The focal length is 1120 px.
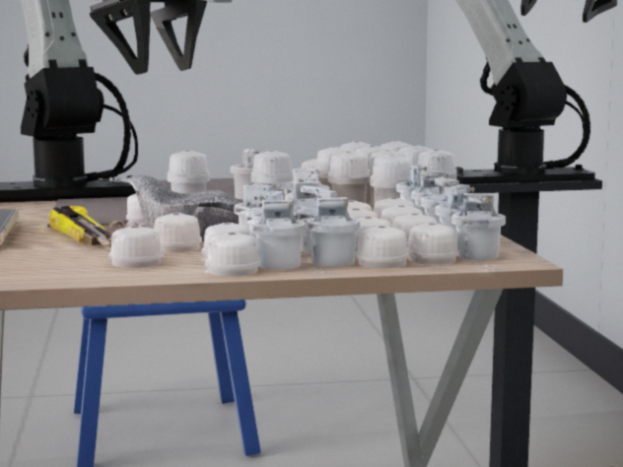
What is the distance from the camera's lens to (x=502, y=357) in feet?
5.17

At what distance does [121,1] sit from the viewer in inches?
45.07

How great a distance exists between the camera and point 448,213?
107.7cm

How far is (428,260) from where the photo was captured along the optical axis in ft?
3.34

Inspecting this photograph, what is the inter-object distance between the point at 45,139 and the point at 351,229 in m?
0.53

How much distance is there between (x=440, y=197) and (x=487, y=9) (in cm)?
50.1

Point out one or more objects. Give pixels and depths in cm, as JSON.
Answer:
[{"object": "low stool", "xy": [90, 357], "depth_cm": 188.6}, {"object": "loose cap", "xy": [230, 250], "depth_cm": 96.9}]

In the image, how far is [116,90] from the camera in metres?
1.41

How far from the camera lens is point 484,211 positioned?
3.444ft

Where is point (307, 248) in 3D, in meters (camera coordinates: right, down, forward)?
(-0.004, 0.015, 1.065)

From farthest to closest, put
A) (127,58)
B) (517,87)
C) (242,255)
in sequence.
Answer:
(517,87), (127,58), (242,255)

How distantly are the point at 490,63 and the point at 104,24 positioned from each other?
0.59 m

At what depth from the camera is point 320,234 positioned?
3.299 ft

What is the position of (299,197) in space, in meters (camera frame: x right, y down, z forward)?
(-0.012, -0.036, 1.122)

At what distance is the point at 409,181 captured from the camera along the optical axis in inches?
49.10

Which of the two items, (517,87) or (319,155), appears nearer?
(319,155)

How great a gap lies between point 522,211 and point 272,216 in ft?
2.01

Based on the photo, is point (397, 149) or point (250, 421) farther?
point (250, 421)
